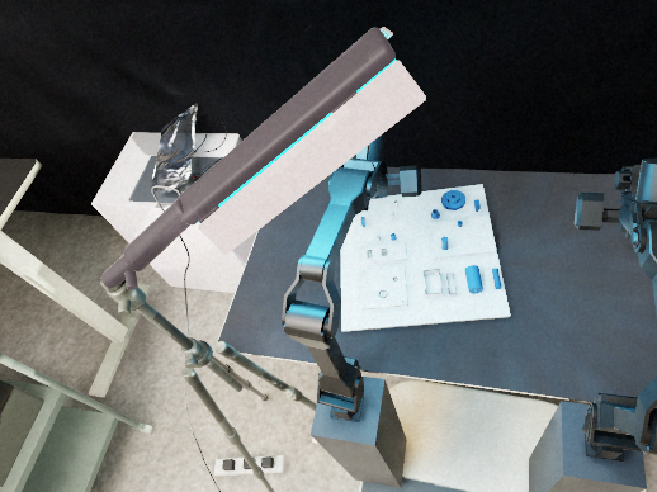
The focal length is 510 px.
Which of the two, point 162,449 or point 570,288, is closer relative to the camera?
point 570,288

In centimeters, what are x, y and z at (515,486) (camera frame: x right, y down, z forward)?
(53.9, 69.2, 145.0)

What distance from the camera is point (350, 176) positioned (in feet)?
2.835

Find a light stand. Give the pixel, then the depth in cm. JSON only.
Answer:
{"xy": [354, 100], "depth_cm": 61.8}

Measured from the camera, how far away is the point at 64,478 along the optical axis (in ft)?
5.984

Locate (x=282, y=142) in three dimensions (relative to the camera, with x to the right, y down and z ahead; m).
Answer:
(-0.059, -0.132, 0.653)

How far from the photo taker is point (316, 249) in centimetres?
79.1

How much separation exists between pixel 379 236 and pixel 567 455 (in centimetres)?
63.1

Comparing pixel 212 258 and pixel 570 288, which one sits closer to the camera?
pixel 570 288

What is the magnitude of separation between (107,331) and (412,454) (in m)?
1.414

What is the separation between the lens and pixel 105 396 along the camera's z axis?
222.8 cm

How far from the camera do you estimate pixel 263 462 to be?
1870 millimetres

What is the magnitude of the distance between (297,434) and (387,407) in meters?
0.900

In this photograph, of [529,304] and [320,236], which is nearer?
[320,236]

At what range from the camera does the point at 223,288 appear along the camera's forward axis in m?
2.360

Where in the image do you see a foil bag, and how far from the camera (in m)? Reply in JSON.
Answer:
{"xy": [173, 136], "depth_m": 1.893}

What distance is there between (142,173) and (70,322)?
38.44 inches

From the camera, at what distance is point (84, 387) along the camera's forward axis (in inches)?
89.58

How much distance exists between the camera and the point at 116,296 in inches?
32.43
